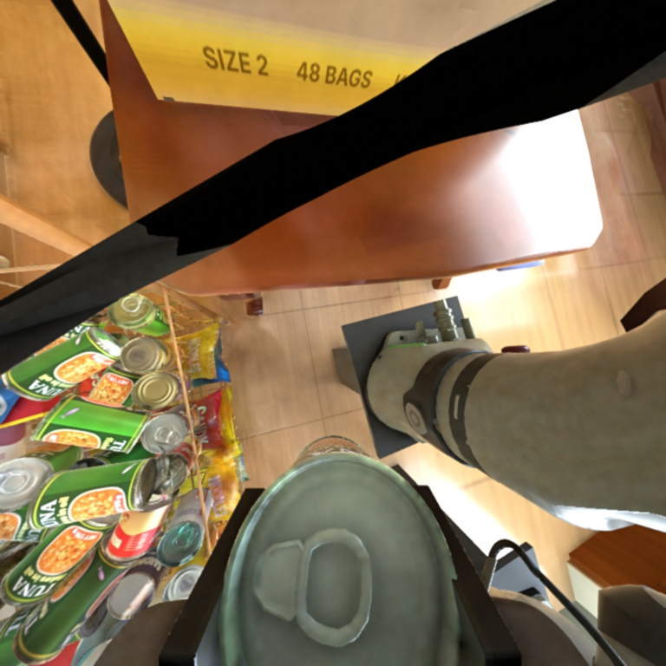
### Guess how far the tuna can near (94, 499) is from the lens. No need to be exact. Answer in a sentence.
The range from the camera to the tuna can near (94, 499) is 9 in.

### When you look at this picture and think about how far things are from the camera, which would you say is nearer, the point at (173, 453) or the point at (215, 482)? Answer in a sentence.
Comparing how far the point at (173, 453) and the point at (215, 482) are from the camera, the nearer is the point at (173, 453).

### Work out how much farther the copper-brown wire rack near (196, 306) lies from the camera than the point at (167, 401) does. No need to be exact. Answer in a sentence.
The additional distance from the camera to the copper-brown wire rack near (196, 306), beyond the point at (167, 401), is 6 in.

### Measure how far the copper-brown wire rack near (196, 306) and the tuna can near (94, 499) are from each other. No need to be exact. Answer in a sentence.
Going straight from the copper-brown wire rack near (196, 306) to the tuna can near (94, 499) covers 13 in.

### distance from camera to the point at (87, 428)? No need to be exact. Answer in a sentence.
The image puts the point at (87, 428) at a depth of 10 in.

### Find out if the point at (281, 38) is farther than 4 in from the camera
Yes.

